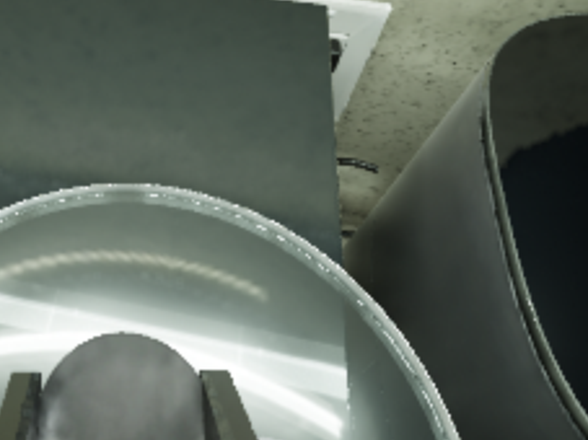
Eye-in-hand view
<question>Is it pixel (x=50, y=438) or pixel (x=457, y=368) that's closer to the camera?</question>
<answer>Pixel (x=50, y=438).</answer>
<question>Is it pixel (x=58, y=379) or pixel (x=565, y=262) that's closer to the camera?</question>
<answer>Pixel (x=58, y=379).</answer>
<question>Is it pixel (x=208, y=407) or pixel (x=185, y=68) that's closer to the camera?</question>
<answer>Pixel (x=208, y=407).</answer>
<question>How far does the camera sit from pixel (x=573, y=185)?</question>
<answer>About 30.5 cm.</answer>
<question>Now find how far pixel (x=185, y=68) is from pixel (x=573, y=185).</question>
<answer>About 17.9 cm.</answer>
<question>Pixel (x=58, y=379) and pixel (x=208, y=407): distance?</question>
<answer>About 3.6 cm.</answer>
